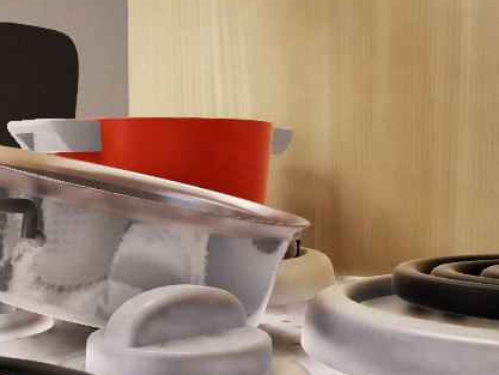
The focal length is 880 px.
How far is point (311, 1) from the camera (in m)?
0.37
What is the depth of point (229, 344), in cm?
16.5
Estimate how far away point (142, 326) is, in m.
0.16
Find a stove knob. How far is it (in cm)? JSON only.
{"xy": [190, 348], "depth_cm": 16.1}
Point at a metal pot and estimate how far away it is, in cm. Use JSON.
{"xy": [20, 216], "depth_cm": 18.8}
